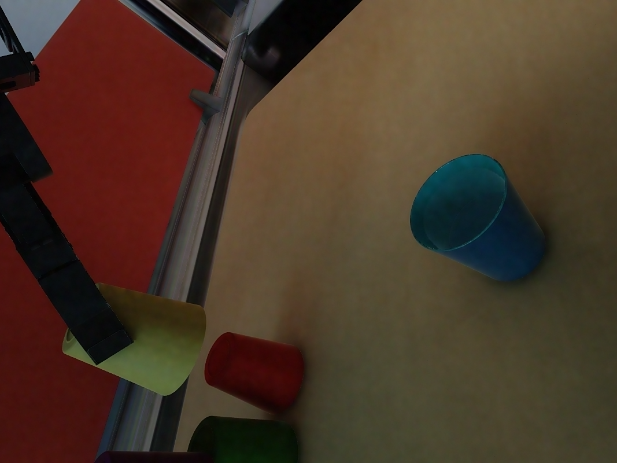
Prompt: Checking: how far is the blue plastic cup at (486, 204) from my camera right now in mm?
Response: Its depth is about 330 mm.

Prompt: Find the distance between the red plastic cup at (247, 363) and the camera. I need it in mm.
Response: The camera is 435 mm from the red plastic cup at (247, 363).

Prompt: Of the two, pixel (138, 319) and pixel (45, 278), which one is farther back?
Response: Pixel (138, 319) is more distant.

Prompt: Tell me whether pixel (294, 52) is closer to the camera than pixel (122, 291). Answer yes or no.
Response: no

